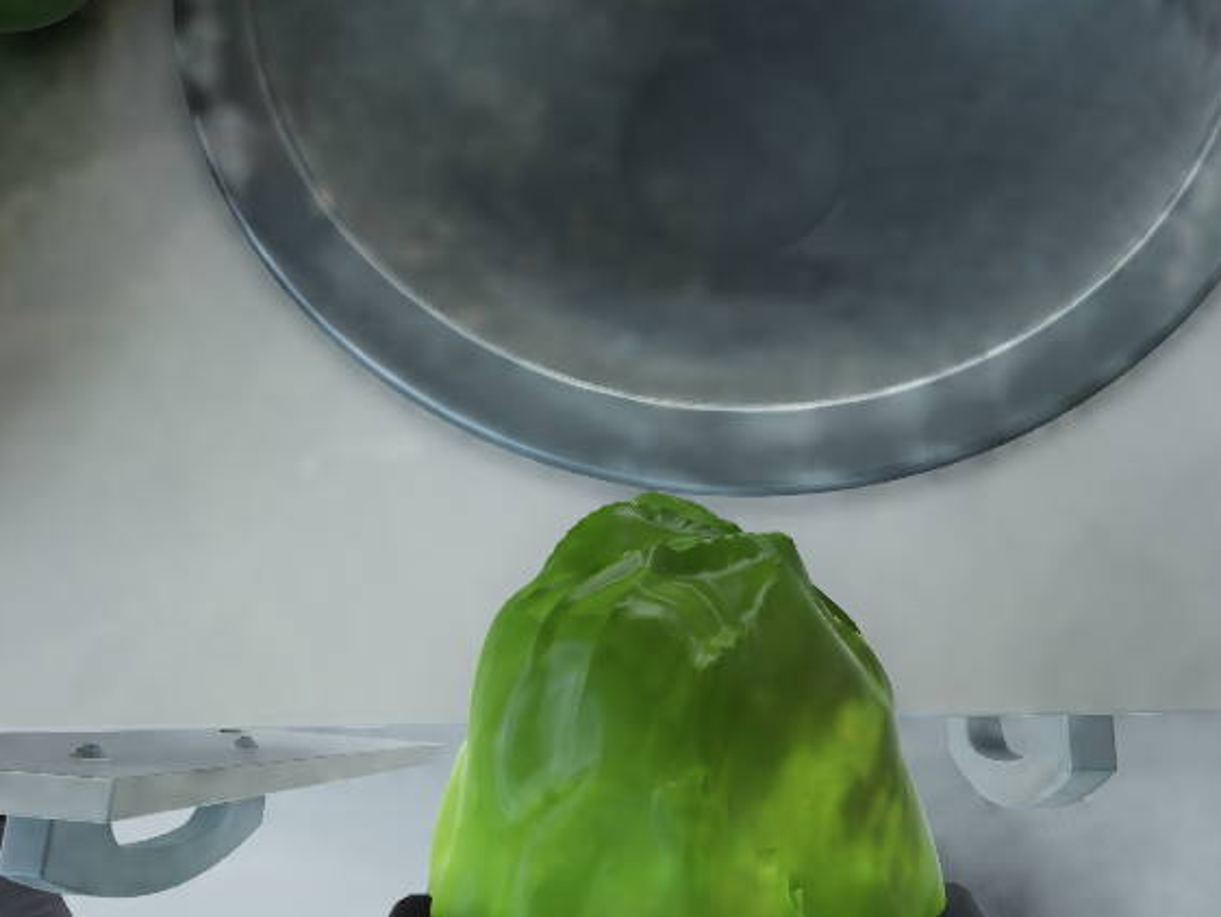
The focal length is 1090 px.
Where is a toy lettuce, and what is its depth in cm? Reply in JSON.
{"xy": [581, 878], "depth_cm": 7.2}
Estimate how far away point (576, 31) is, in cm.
21.9
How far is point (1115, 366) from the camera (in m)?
0.143
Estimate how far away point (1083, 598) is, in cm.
13.9
